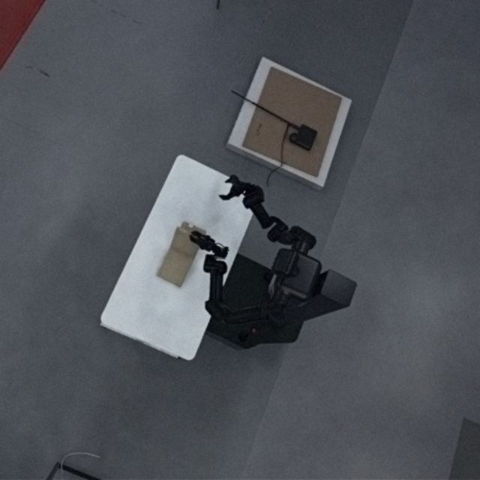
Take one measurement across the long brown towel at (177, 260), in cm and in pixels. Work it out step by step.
Real span ≈ 39.3 cm
Edges: (168, 281), (193, 225)
Span in pixels = √((193 − 168)² + (281 − 225)²) = 61 px
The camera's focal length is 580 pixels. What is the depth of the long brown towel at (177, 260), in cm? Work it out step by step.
Distance from the camera = focal length × real span ÷ span in pixels = 580 × 39.3 ÷ 61 = 373.7 cm
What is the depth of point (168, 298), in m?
3.50
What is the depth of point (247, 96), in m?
4.78
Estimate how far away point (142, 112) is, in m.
4.62
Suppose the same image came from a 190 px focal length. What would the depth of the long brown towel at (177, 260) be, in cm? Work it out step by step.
Distance from the camera = focal length × real span ÷ span in pixels = 190 × 39.3 ÷ 61 = 122.4 cm
